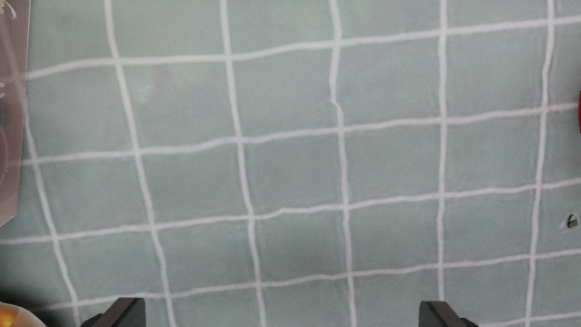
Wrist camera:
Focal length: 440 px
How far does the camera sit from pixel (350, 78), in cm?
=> 20.1 centimetres
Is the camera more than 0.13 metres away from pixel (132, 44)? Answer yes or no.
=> Yes
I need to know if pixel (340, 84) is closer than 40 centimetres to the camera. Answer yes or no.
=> Yes
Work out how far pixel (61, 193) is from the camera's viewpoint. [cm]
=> 21.1 centimetres
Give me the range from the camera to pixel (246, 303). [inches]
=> 9.2 inches
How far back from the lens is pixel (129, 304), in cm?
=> 12.9 centimetres
